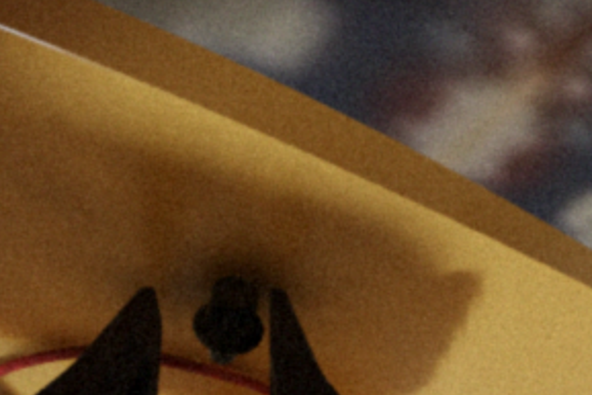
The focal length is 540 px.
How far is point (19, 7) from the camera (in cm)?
7.4
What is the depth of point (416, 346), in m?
0.143
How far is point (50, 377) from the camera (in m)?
0.174
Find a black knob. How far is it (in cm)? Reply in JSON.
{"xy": [224, 338], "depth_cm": 11.2}
